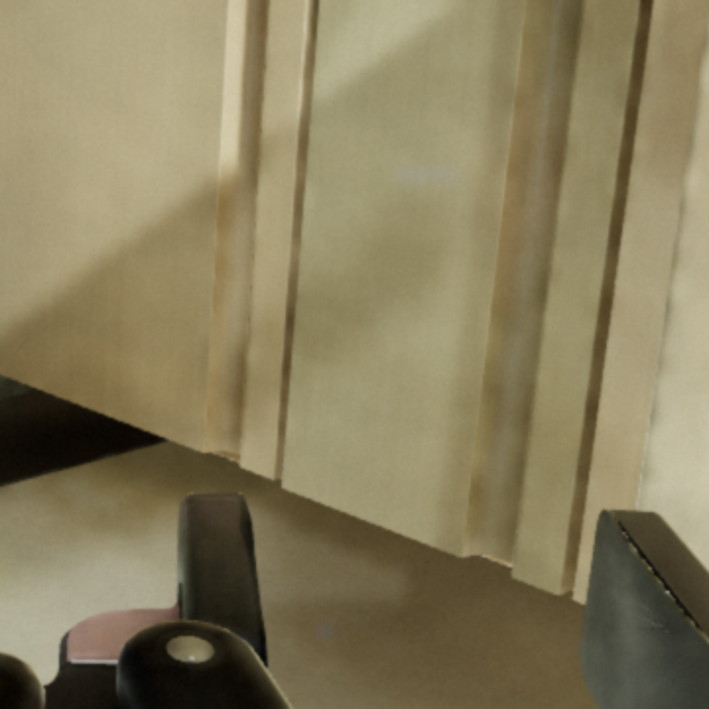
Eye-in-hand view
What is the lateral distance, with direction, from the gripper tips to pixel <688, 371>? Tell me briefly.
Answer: Best guess: 0.041 meters right.
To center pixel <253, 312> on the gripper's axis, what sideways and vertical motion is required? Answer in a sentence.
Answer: The gripper should go 0.006 meters right and 0.082 meters down.
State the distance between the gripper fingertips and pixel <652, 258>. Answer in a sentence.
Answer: Pixel <652, 258> is 0.339 meters away.
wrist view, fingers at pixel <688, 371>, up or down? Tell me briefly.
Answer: Up.
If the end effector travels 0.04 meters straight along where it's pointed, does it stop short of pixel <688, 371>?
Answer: nope
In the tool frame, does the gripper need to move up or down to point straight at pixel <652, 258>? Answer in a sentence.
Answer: Go down.
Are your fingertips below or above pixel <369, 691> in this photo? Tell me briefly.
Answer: The fingertips appear above pixel <369, 691> in the photo.
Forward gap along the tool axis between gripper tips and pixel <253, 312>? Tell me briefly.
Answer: 0.437 meters ahead.
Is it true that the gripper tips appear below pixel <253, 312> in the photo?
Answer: Yep.
